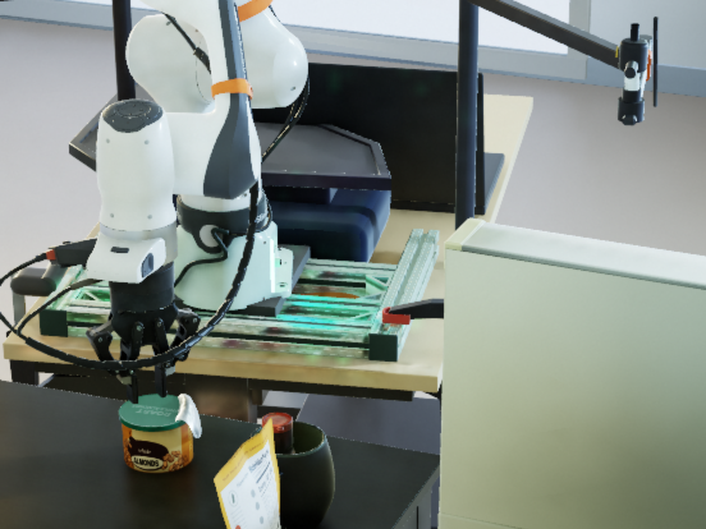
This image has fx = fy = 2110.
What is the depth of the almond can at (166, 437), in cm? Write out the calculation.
Physical span ≈ 10.6 cm
Endpoints: (124, 459), (200, 421)
Apparent span = sqrt((200 - 124)^2 + (459 - 421)^2) = 85 px
Distance = focal length * physical span / apparent span = 2110 * 10.6 / 85 = 263.1 cm
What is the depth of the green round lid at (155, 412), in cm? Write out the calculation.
Physical span ≈ 7.2 cm
Endpoints: (119, 412), (178, 412)
Apparent span = 178 - 119 = 59 px
Distance = focal length * physical span / apparent span = 2110 * 7.2 / 59 = 257.5 cm
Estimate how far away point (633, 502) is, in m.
2.11
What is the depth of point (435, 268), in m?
3.17
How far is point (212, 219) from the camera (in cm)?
284.9
